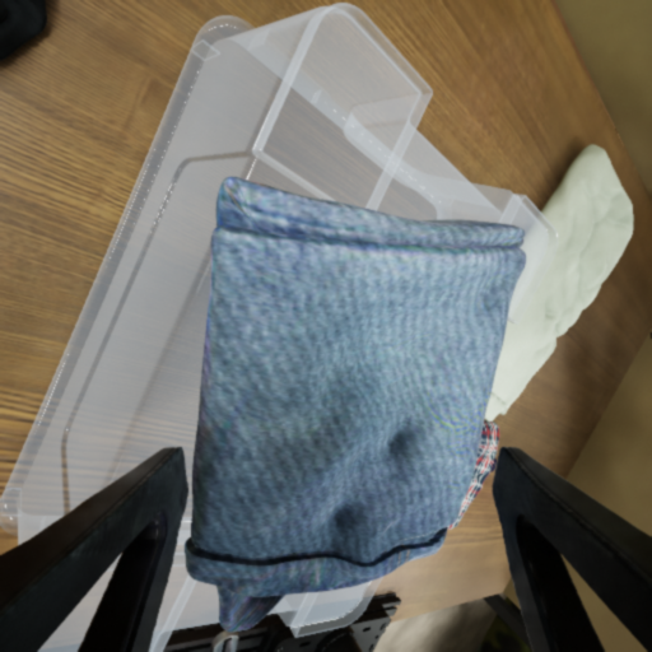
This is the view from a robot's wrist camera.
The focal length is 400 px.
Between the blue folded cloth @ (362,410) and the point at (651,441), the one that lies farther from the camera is the point at (651,441).
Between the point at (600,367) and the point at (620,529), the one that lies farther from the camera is the point at (600,367).
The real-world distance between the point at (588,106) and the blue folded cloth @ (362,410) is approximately 20.3 inches.
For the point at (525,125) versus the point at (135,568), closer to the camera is the point at (135,568).
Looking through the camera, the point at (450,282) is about 7.8 inches away.
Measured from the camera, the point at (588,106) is 19.2 inches away.
